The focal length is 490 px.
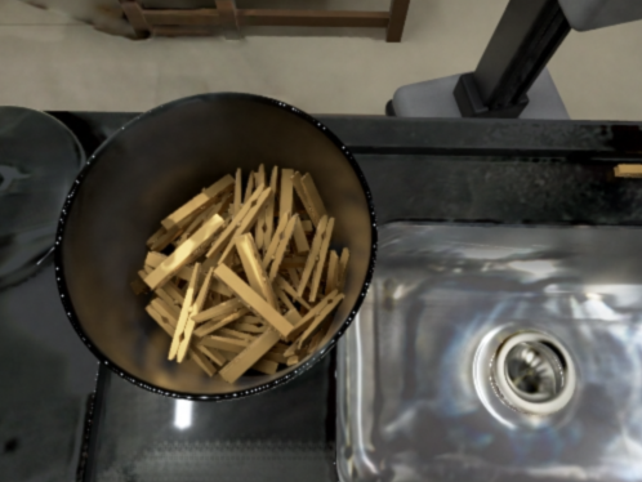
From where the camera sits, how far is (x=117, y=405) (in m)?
0.51

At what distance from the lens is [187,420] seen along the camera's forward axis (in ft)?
1.66

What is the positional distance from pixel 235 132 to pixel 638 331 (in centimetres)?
62.4

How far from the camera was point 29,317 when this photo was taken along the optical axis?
0.52 metres

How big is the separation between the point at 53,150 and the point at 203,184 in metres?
0.21

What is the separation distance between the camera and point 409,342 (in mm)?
687

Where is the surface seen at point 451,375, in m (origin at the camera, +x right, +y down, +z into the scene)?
(0.177, 0.182, 0.678)

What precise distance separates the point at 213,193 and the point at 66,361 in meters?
0.23

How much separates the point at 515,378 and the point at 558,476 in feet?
0.41

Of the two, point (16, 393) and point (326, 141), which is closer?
point (326, 141)

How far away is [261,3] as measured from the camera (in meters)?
1.72

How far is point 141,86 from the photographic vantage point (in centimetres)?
162.2

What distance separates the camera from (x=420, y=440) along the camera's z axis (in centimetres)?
65.2

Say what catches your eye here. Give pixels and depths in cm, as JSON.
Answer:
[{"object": "clothespin", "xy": [632, 172], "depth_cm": 57.0}]

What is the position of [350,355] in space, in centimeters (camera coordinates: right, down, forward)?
(3.9, 15.3, 67.2)

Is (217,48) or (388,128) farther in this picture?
(217,48)

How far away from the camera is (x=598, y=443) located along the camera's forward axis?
653 millimetres

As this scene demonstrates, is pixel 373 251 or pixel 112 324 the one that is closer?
pixel 373 251
